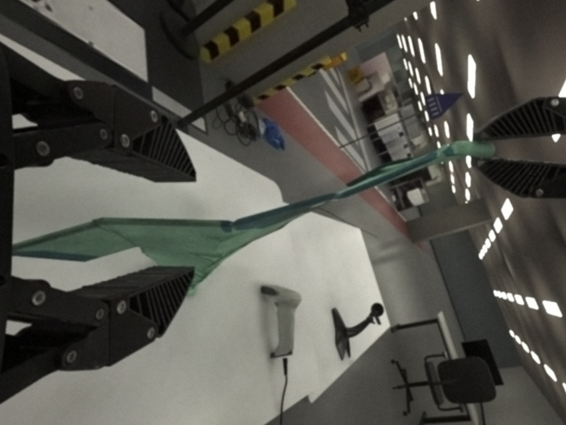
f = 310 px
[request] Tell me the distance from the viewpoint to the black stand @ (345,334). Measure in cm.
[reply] roughly 112.8 cm
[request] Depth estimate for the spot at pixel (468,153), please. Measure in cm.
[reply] roughly 24.4 cm
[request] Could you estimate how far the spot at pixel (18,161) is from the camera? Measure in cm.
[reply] roughly 8.5 cm
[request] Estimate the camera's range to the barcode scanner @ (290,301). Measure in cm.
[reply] roughly 69.8 cm
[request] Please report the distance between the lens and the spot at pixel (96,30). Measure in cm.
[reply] roughly 161.3 cm
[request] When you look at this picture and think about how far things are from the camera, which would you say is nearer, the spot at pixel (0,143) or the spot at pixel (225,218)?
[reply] the spot at pixel (0,143)
